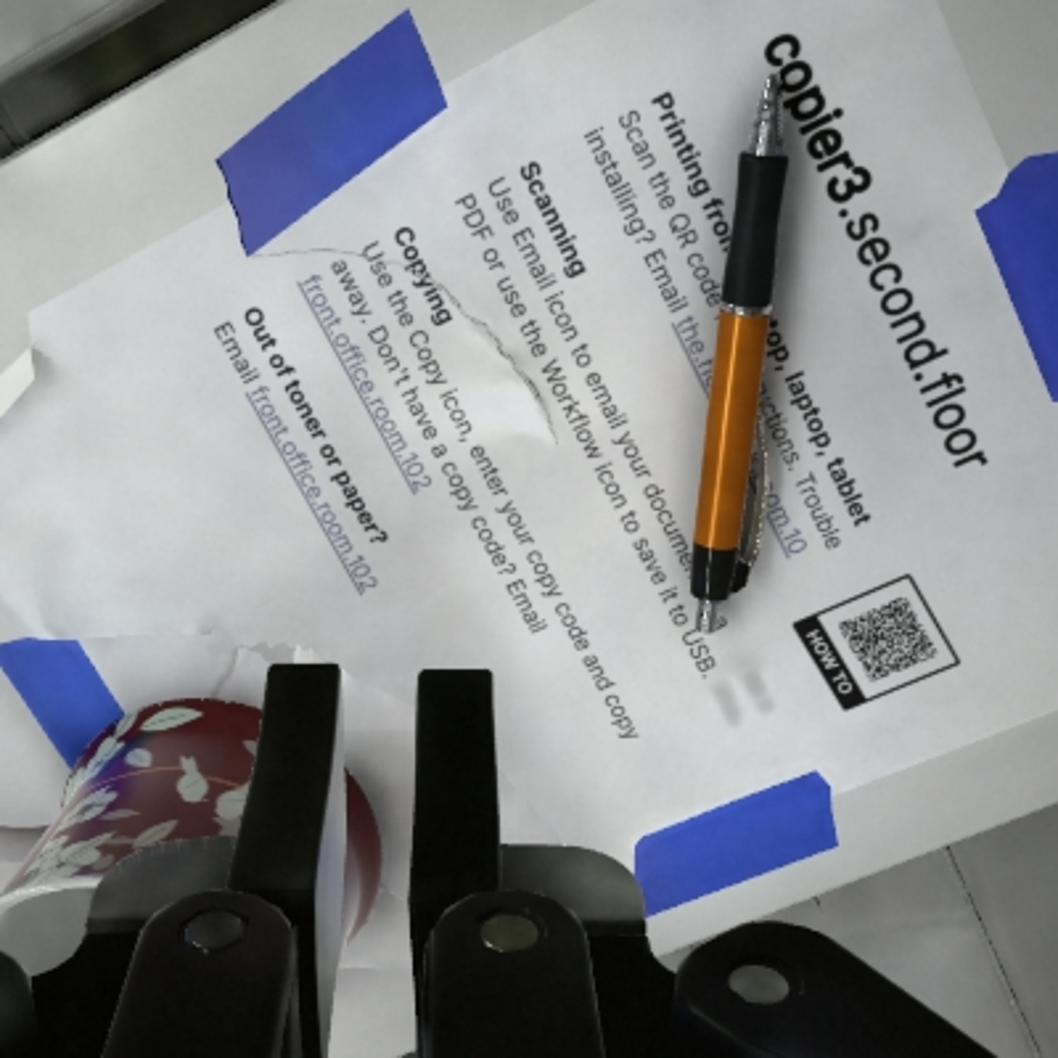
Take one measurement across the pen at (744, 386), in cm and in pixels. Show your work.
Real span ~ 12.9 cm
Opposite edges: (721, 600), (779, 74)
Span in pixels = sqrt((779 - 721)**2 + (600 - 74)**2) = 529 px
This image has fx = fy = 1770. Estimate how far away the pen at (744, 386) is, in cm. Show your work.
Distance from the camera = focal length * real span / span in pixels = 1770 * 12.9 / 529 = 43.2 cm
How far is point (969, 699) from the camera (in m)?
0.462
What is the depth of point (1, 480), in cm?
47.1
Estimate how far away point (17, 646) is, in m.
0.489
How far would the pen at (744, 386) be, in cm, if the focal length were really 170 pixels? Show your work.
Distance from the camera = focal length * real span / span in pixels = 170 * 12.9 / 529 = 4.1 cm
